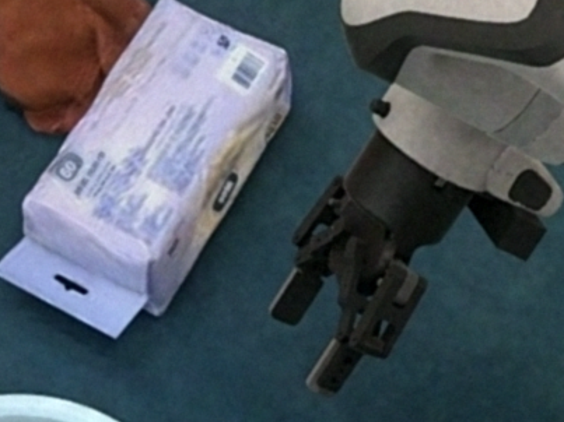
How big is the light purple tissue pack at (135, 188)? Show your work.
Real size ≈ 25.1 cm
Edge pixels: (61, 308), (234, 30)
Size in pixels = sqrt((234 - 61)^2 + (308 - 30)^2) = 327 px
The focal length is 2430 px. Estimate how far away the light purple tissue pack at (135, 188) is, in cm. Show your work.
Depth = focal length * real size / size in pixels = 2430 * 25.1 / 327 = 186.5 cm
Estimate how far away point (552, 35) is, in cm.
122.6
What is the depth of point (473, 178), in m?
1.52
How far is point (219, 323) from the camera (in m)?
1.81
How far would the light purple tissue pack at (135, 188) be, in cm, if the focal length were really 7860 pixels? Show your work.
Depth = focal length * real size / size in pixels = 7860 * 25.1 / 327 = 603.3 cm
